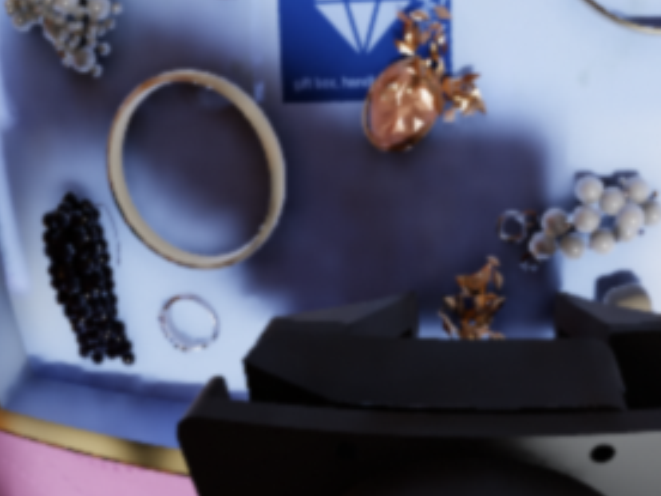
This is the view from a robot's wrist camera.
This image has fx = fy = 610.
Estimate, in the real 3D scene, the distance from the black bead bracelet at column 77, row 274 to the pearl bracelet at column 640, row 188.
1. 196mm 2. 137mm
Answer:
1
Estimate, in the real 3D scene, the distance from the rose gold earring at column 477, row 291 to pixel column 310, row 214.
1. 29mm 2. 58mm
Answer:
2
Estimate, in the real 3D scene, the distance from pixel column 472, row 77 to the gold bangle at column 128, row 214.
1. 271mm 2. 125mm 3. 58mm
Answer:
2
Estimate, in the real 3D scene, the distance from pixel column 556, row 401 to pixel column 389, row 25.
1. 118mm 2. 49mm 3. 182mm 4. 76mm
Answer:
1
Estimate, in the real 3D scene, the distance from pixel column 13, row 485 to pixel column 362, row 283.
1. 530mm 2. 1037mm 3. 271mm
Answer:
3
What depth would a depth sensor at the camera report for the black bead bracelet at column 77, row 274?
1. 460mm 2. 218mm
Answer:
2
please estimate depth for the rose gold earring at column 477, row 291
1. 377mm 2. 88mm 3. 182mm 4. 783mm
Answer:
3
please estimate depth for the gold bangle at column 128, row 214
1. 207mm 2. 123mm
Answer:
1
